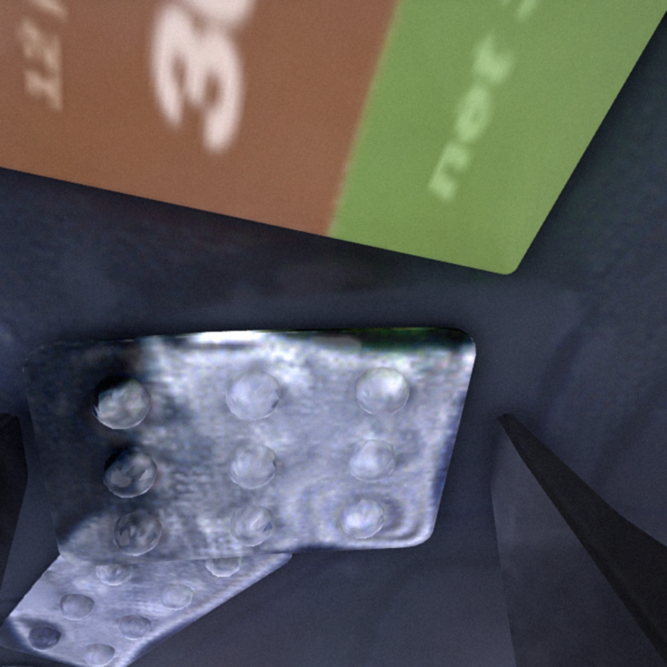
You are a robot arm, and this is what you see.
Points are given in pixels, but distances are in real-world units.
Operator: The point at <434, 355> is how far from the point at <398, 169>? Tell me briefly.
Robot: Roughly 3 cm in a straight line.
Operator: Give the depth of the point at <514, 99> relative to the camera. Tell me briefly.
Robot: About 6 cm.
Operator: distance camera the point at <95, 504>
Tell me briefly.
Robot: It's 10 cm away.
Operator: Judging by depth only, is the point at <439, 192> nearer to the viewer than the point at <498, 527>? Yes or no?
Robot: Yes.
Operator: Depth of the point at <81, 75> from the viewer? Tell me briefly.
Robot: Roughly 6 cm from the viewpoint.
